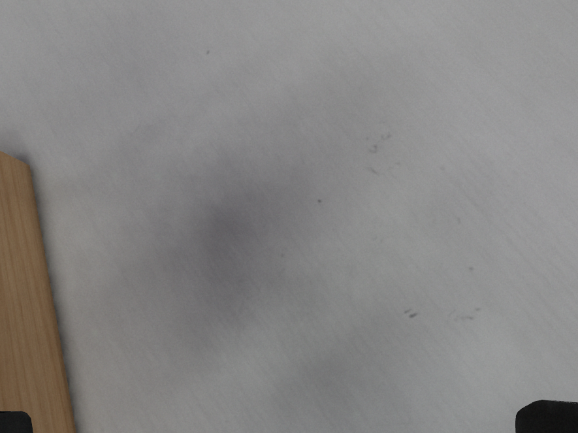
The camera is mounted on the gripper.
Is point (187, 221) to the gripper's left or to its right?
Point (187, 221)? left.
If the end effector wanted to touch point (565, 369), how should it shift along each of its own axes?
Go 5.4 inches right, 2.7 inches down and 3.7 inches forward.
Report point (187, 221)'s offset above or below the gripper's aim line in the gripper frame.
The gripper should go 0.6 inches down.
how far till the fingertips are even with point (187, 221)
About 5.5 inches.
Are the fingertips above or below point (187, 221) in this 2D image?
The fingertips appear below point (187, 221) in the 2D image.
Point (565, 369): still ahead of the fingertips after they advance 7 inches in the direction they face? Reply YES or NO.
NO
